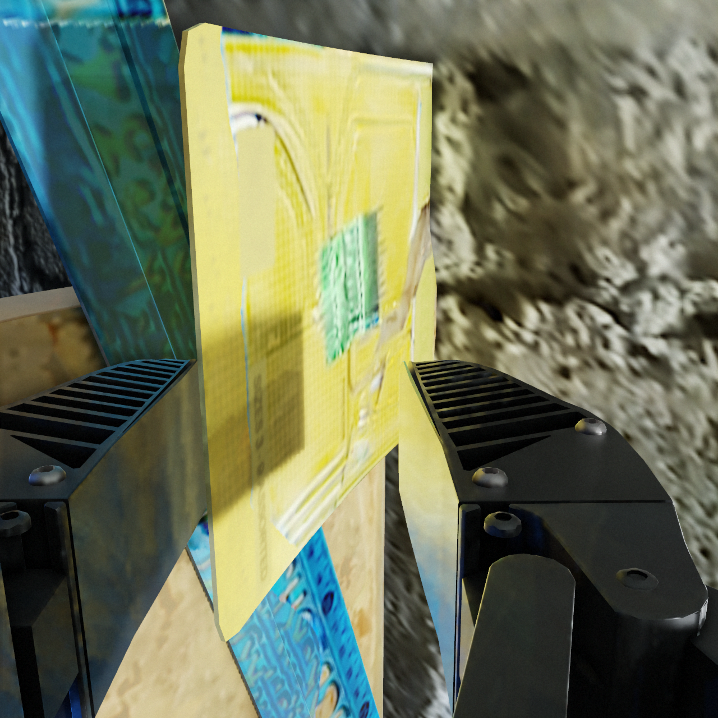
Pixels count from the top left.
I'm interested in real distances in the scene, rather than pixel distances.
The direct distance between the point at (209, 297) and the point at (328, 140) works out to 54 mm.
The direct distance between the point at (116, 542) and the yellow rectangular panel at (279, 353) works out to 56 mm.
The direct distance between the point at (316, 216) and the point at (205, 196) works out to 43 mm.
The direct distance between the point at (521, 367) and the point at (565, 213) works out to 46 mm.
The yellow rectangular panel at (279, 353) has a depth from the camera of 142 mm.
